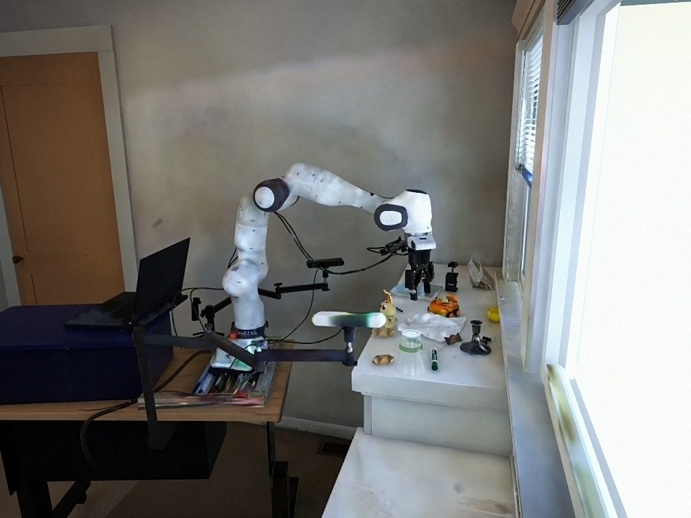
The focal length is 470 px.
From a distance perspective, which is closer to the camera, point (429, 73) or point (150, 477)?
point (150, 477)

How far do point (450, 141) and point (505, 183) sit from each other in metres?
0.327

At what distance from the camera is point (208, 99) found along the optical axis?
2513mm

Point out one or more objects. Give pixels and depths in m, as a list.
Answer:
- orange toy car [439, 306]: 1.693 m
- clear plastic zip bag [477, 272]: 2.084 m
- dark metal holder [478, 348]: 1.442 m
- white crumpled sheet [435, 328]: 1.613 m
- laptop [129, 310]: 1.778 m

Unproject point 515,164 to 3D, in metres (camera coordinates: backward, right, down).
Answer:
(-1.766, 0.635, -0.355)

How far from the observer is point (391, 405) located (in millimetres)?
1365

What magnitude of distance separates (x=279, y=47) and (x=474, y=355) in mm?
1782

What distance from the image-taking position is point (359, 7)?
87.10 inches

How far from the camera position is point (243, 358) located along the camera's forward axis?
3.908ft

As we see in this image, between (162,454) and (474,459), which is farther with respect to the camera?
(162,454)

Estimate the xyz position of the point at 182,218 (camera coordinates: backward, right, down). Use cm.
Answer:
(-272.1, -93.9, -23.5)

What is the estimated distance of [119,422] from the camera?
67.99 inches

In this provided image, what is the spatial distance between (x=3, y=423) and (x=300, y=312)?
1.400 metres

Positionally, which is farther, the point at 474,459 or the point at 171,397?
the point at 171,397

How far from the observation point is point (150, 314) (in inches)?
68.18

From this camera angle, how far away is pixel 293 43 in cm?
232.9

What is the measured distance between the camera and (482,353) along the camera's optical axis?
56.26 inches

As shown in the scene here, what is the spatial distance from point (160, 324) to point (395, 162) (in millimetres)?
1311
